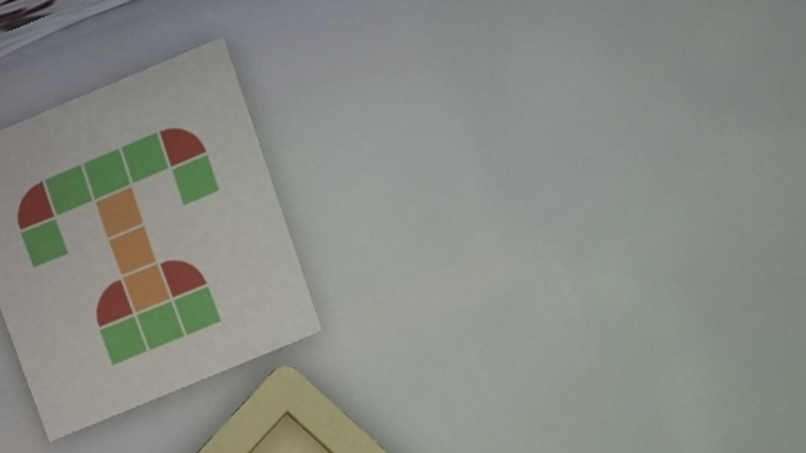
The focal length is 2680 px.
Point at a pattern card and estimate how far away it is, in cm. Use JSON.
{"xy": [159, 273], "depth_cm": 77.4}
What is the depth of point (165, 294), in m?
0.773
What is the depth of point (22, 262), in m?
0.771
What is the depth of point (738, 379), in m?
0.784
